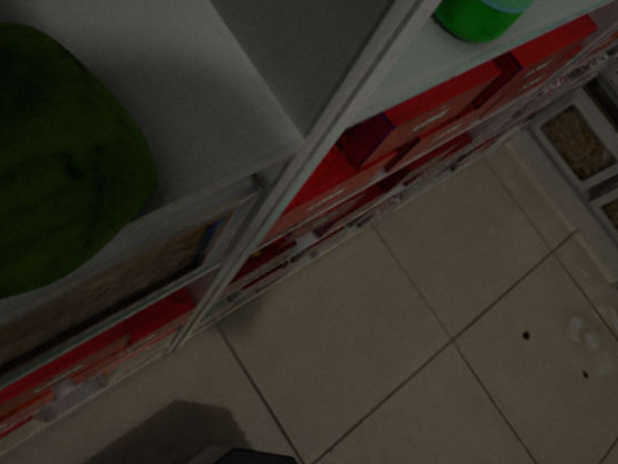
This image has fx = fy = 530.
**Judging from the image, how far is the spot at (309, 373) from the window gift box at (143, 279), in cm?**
Roughly 73.7 cm in a straight line.

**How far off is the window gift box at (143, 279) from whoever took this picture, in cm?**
About 39.9 cm from the camera.

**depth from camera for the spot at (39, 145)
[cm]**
It's 19.5 cm away.

